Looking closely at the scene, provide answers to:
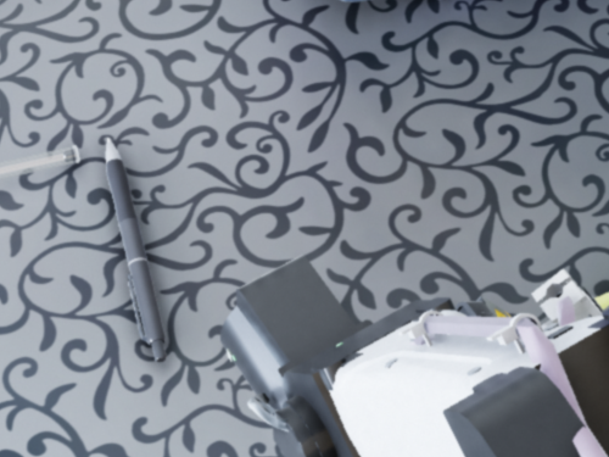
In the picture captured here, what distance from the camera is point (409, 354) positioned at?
28.80 inches

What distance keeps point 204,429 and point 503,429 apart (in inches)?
19.09

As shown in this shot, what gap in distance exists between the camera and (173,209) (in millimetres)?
1123

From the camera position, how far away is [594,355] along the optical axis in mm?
618

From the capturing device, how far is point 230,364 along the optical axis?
1069 mm

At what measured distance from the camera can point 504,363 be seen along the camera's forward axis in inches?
25.06

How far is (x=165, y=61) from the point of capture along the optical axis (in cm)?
117.9

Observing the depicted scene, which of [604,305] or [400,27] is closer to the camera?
[604,305]

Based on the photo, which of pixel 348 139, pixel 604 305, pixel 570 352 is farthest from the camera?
pixel 348 139

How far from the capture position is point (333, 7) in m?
1.199

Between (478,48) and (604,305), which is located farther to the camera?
(478,48)

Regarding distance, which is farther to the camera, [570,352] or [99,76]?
[99,76]

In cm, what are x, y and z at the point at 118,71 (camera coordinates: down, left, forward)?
(-9.7, 11.5, 117.5)

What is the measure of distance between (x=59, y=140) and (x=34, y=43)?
7.6 centimetres

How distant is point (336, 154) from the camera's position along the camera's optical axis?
114.2 centimetres

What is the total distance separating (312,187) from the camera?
3.706ft

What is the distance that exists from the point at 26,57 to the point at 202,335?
0.745 feet

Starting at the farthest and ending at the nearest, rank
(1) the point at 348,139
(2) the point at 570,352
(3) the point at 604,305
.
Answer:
(1) the point at 348,139 > (3) the point at 604,305 > (2) the point at 570,352

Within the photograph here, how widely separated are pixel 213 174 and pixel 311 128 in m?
0.067

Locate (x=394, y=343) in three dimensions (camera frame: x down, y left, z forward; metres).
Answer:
(0.046, -0.036, 0.763)

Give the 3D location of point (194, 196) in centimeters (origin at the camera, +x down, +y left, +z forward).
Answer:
(-1.9, 6.5, 112.7)

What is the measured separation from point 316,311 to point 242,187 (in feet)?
0.856

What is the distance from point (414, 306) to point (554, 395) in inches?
9.21
